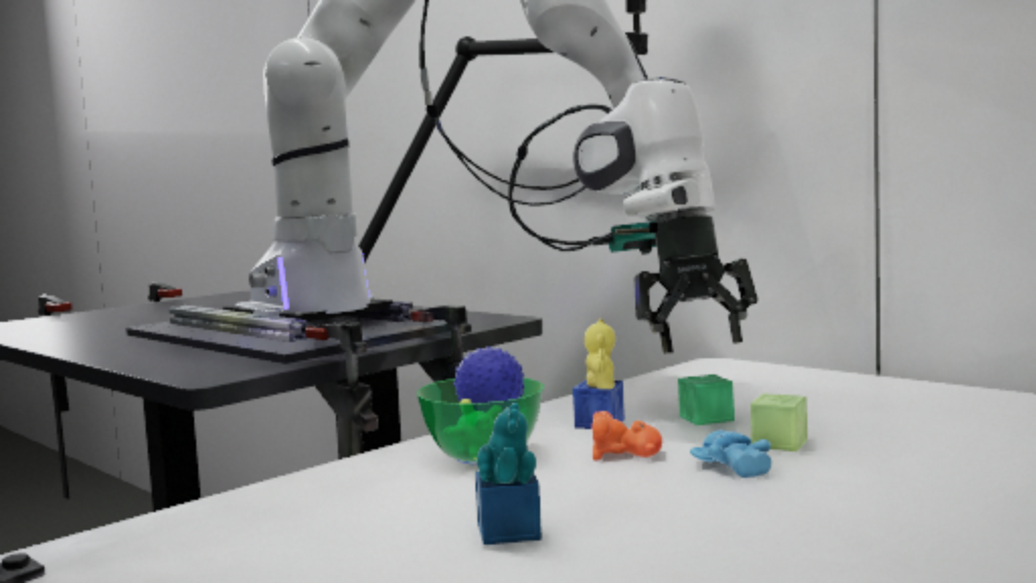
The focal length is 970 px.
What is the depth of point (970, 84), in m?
1.37
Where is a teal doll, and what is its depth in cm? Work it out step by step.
Location: (508, 468)
Edges: (506, 408), (506, 483)
Size in pixels = 483 - 408 = 75 px
True size: about 6.8 cm
Distance from the camera = focal length * true size / size in pixels = 970 * 6.8 / 75 = 87.9 cm
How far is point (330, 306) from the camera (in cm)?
139.2
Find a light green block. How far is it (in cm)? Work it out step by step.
Location: (792, 434)
Edges: (751, 422), (807, 422)
Size in pixels = 807 - 751 = 56 px
True size: about 6.7 cm
Distance from the camera = focal length * true size / size in pixels = 970 * 6.7 / 56 = 116.1 cm
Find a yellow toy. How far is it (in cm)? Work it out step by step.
Location: (599, 355)
Edges: (599, 319), (599, 388)
Size in pixels = 388 - 319 = 69 px
True size: about 9.3 cm
Distance from the camera = focal length * true size / size in pixels = 970 * 9.3 / 69 = 130.7 cm
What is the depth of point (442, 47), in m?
2.14
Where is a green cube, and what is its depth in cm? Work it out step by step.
Location: (713, 399)
Edges: (678, 399), (734, 399)
Size in pixels = 734 - 678 = 56 px
True size: about 7.4 cm
Distance from the camera = focal length * true size / size in pixels = 970 * 7.4 / 56 = 128.2 cm
